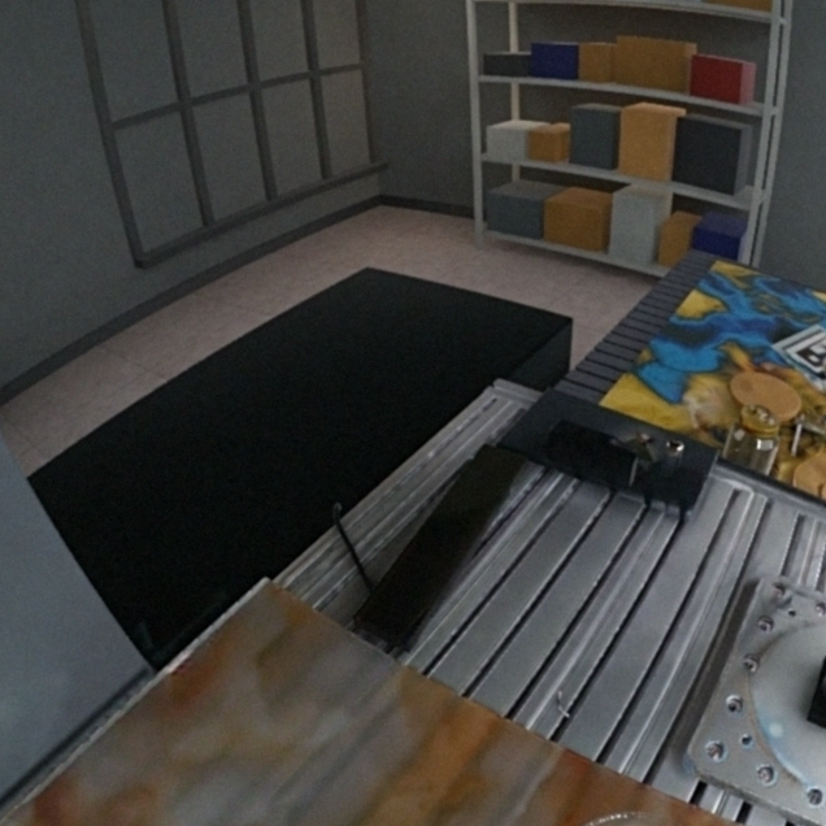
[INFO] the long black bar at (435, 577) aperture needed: 5.8 centimetres
